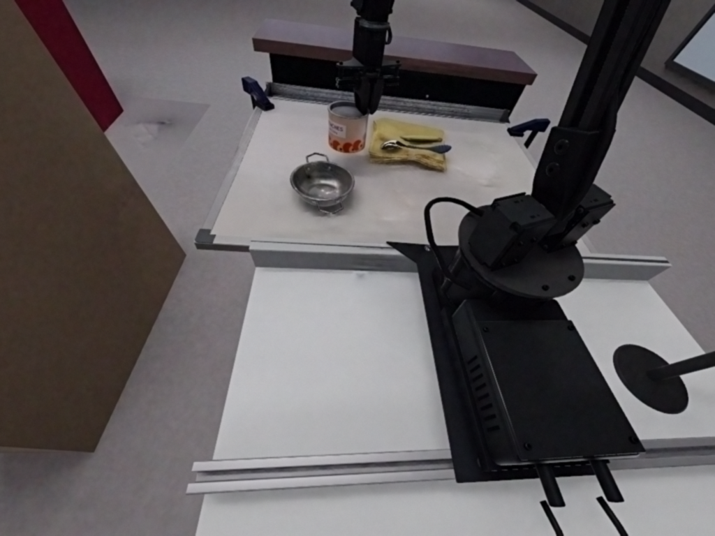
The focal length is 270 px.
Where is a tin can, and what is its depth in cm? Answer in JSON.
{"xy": [346, 116], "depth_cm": 42.5}
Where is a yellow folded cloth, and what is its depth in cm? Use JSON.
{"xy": [390, 126], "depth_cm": 56.8}
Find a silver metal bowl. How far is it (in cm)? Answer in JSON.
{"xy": [304, 179], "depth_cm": 44.5}
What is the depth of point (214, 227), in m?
0.38
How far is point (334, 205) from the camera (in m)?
0.43
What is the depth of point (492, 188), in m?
0.50
